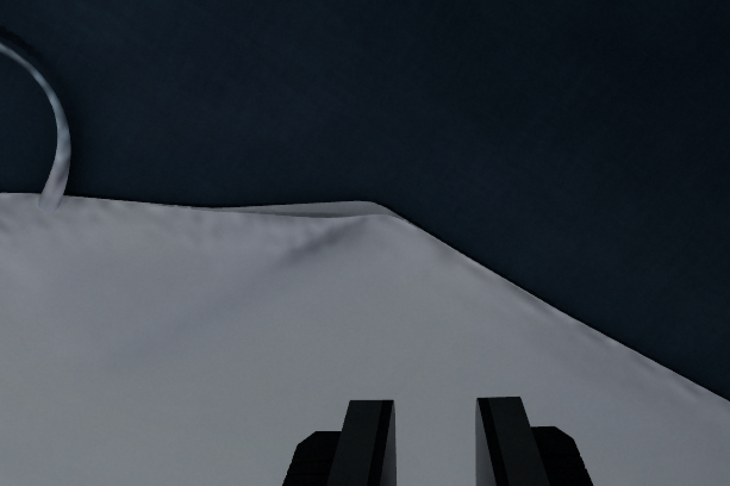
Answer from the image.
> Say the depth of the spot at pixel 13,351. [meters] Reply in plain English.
The spot at pixel 13,351 has a depth from the camera of 0.278 m.
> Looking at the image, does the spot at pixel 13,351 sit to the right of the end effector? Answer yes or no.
no
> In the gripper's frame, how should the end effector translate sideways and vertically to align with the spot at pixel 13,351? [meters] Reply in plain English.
To center the spot at pixel 13,351 on the tool axis, the gripper moves 0.114 m left and 0.020 m down.
